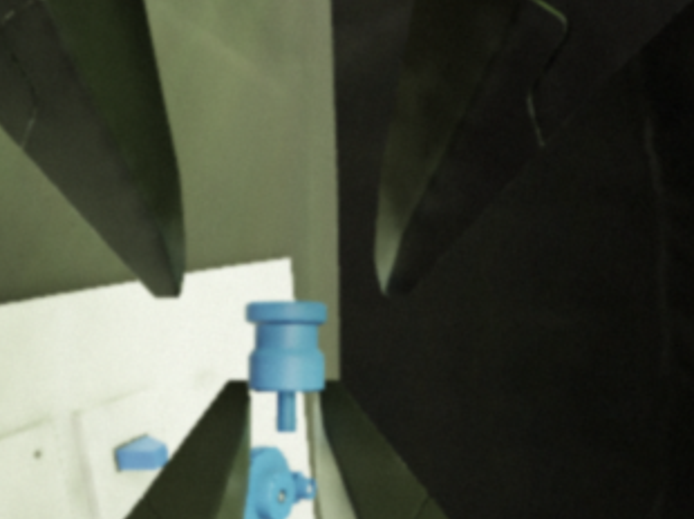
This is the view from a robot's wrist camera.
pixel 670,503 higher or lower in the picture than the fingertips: lower
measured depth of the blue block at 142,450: 252 millimetres
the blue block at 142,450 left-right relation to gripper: left
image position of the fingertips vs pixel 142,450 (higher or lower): higher
